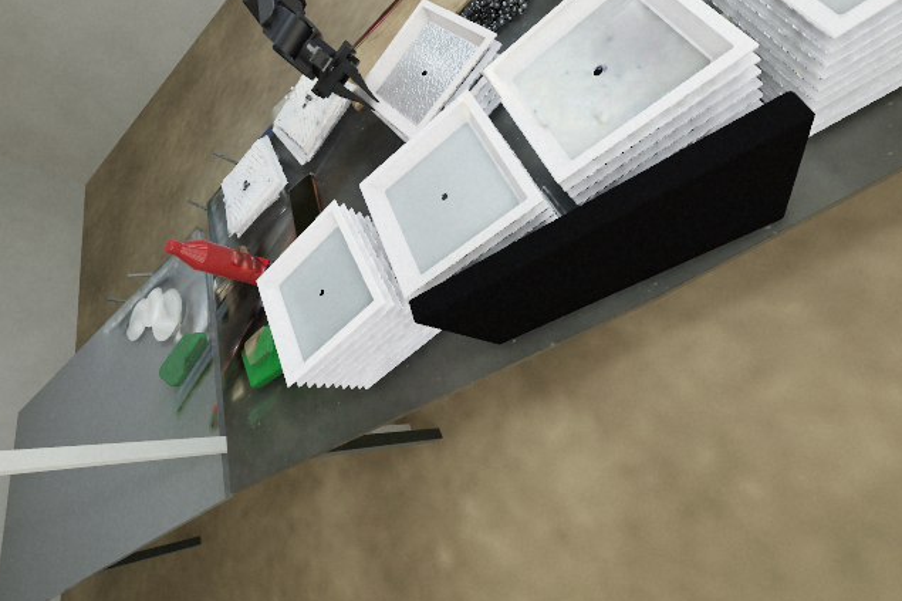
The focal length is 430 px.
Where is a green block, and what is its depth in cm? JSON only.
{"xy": [192, 350], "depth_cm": 117.4}
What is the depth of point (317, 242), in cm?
68.6
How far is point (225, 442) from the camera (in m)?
0.973
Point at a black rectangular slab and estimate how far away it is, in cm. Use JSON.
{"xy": [627, 252], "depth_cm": 45.8}
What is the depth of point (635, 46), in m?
0.465
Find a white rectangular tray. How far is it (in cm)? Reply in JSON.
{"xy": [433, 73], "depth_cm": 73.4}
